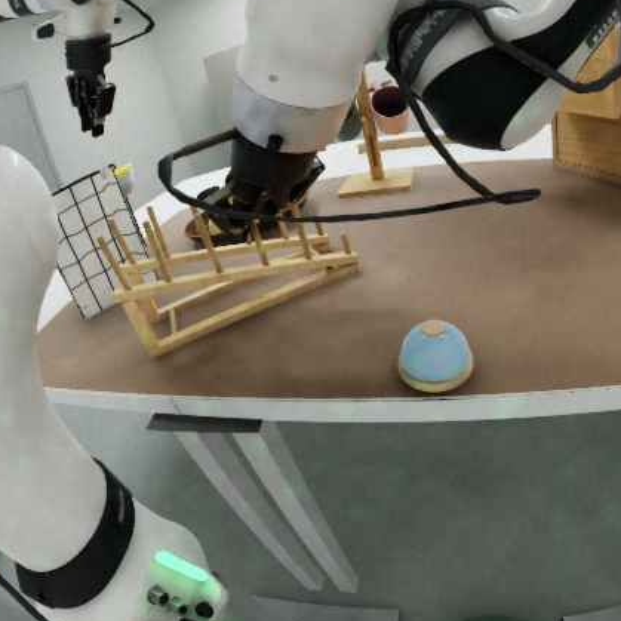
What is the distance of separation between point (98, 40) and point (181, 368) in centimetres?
49.4

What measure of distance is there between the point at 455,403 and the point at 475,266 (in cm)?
22.4

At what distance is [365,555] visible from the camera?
86.0cm

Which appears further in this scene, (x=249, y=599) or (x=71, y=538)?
(x=249, y=599)

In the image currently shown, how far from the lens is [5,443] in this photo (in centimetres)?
16.3

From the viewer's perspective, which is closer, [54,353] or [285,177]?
[285,177]

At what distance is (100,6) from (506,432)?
1380mm

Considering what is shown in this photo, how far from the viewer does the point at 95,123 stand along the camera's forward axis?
527 mm

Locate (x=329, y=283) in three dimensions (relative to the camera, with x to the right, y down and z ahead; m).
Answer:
(0.025, -0.034, 0.501)

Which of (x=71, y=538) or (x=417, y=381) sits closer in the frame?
(x=71, y=538)

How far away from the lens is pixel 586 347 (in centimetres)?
29.0

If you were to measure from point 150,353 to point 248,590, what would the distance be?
78.3 centimetres

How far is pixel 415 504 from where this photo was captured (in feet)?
3.106

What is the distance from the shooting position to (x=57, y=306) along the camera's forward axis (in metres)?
0.767

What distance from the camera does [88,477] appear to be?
0.747 feet

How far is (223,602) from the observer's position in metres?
0.277

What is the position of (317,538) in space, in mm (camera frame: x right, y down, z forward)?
(7, 391, 593)
